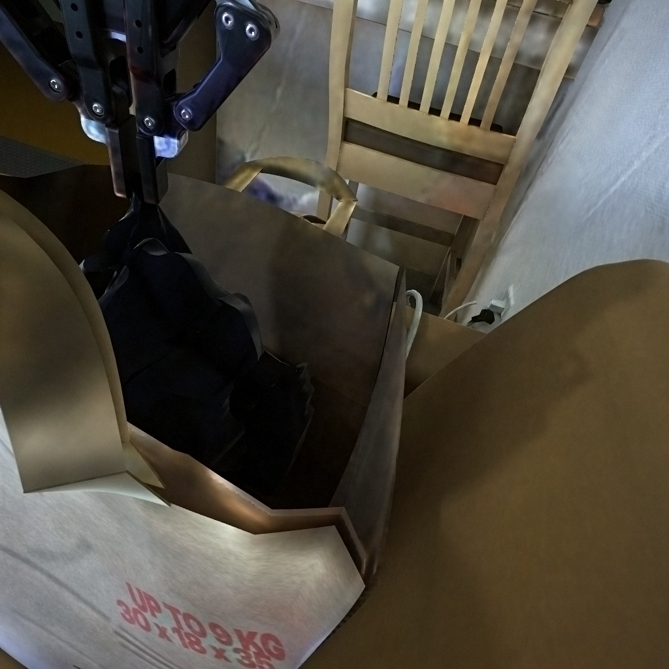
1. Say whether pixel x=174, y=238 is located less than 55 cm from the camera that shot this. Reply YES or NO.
YES.
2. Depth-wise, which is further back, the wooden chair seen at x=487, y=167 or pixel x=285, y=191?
pixel x=285, y=191
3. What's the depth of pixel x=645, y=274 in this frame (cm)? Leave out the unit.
24.8
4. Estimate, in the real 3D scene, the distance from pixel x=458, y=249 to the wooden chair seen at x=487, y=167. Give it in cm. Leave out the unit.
56.0
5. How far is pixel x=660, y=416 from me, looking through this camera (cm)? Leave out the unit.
17.0
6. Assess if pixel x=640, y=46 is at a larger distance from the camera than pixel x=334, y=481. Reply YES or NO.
YES.
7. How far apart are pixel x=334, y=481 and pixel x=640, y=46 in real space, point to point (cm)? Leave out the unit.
79.8
